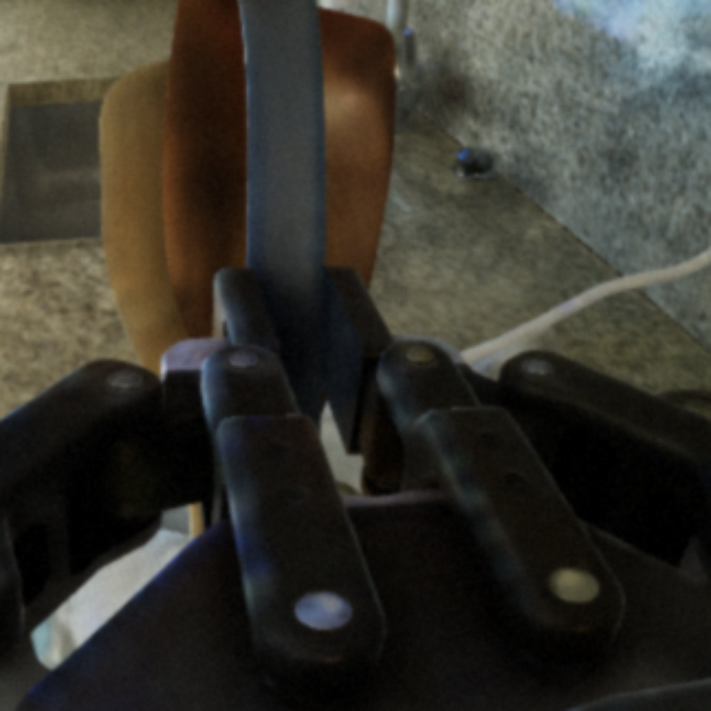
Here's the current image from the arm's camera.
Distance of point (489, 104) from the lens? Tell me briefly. Looks like 88.7 cm.
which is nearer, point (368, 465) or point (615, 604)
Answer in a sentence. Point (615, 604) sits closer.
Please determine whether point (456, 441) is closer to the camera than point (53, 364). yes
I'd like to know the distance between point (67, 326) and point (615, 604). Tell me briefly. 55.9 cm or so.
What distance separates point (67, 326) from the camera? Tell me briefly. Close to 58.9 cm.
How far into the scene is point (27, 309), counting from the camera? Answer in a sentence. The camera is 60.2 cm from point (27, 309).
